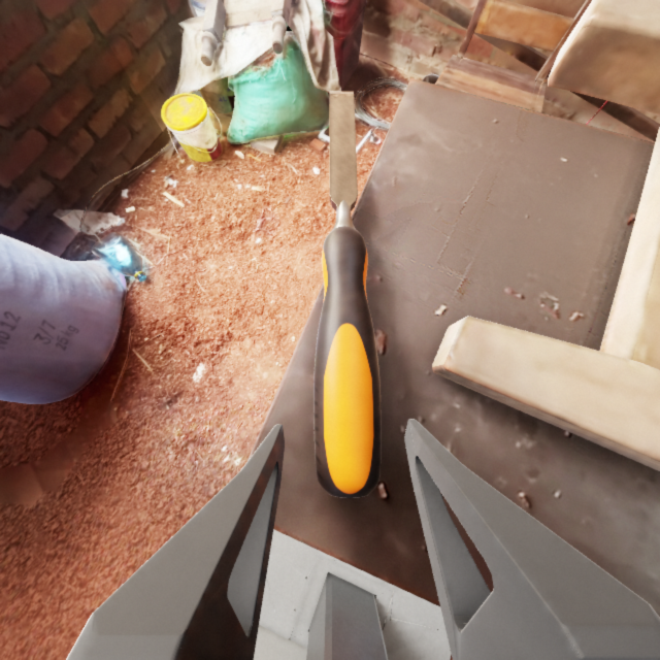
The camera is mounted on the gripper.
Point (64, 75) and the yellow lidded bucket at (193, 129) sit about three hundred seventy-eight millimetres from each other.
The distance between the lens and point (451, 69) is nine hundred forty-three millimetres.
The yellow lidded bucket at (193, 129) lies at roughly one thousand forty millimetres from the camera.
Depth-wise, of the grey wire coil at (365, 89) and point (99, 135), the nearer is point (99, 135).
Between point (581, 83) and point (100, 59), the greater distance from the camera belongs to point (100, 59).
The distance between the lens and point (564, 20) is eight hundred eight millimetres.
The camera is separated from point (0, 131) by seven hundred eighty-five millimetres.
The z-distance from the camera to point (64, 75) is eight hundred fifty-five millimetres.
